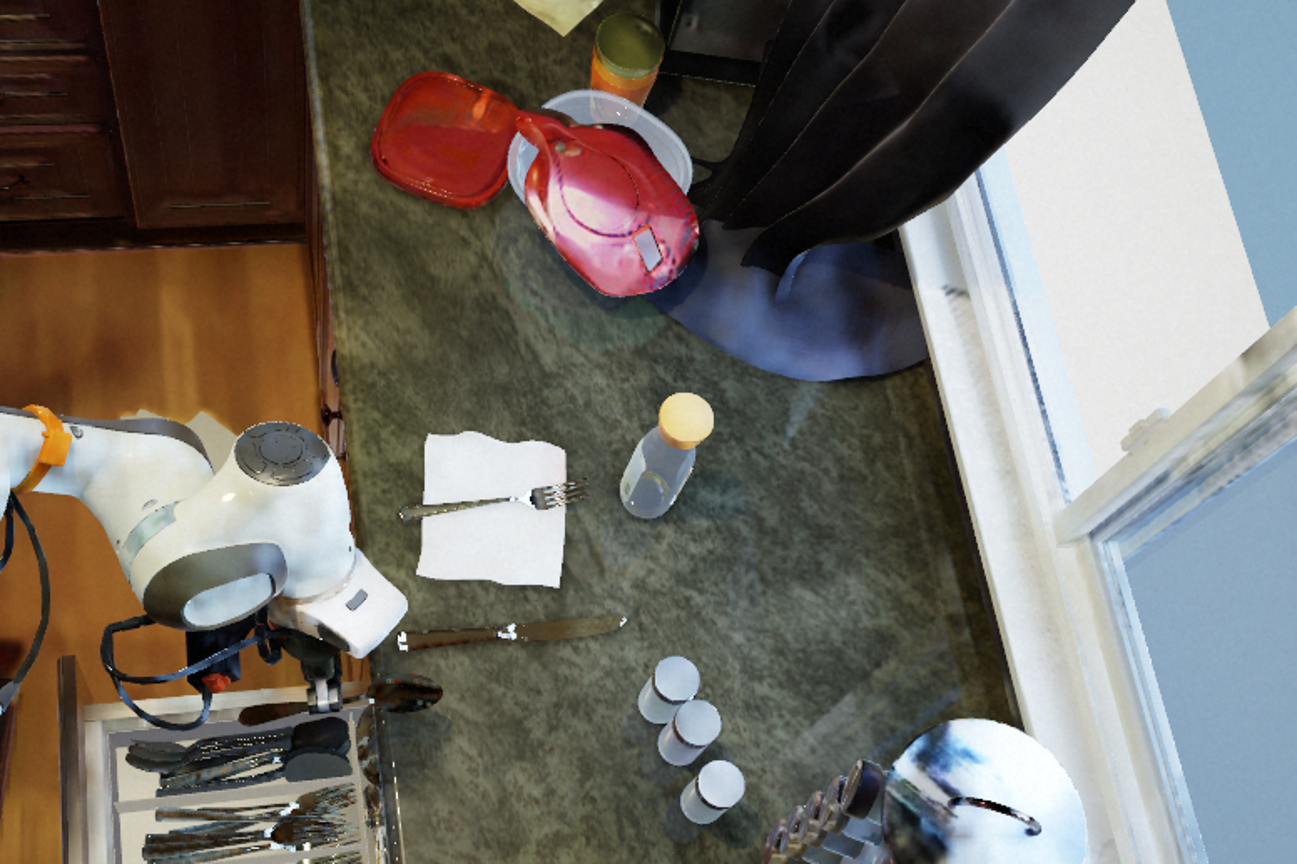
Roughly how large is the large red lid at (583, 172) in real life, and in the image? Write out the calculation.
Actual span ≈ 23.3 cm
Edges: (535, 107), (666, 284)
Apparent span = sqrt((666 - 535)^2 + (284 - 107)^2) = 220 px
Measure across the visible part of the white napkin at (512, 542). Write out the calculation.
Actual span ≈ 14.3 cm
Edges: (422, 537), (563, 546)
Apparent span = sqrt((563 - 422)^2 + (546 - 537)^2) = 141 px
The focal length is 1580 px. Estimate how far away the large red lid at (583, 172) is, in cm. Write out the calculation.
Distance = focal length * actual span / apparent span = 1580 * 23.3 / 220 = 167.3 cm
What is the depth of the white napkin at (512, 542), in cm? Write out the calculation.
Distance = focal length * actual span / apparent span = 1580 * 14.3 / 141 = 160.2 cm
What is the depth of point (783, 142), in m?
1.724
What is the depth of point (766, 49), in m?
1.783
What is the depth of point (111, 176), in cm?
248.7
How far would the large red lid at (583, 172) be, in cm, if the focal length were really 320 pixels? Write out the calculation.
Distance = focal length * actual span / apparent span = 320 * 23.3 / 220 = 33.9 cm
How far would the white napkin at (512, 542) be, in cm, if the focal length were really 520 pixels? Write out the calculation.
Distance = focal length * actual span / apparent span = 520 * 14.3 / 141 = 52.7 cm
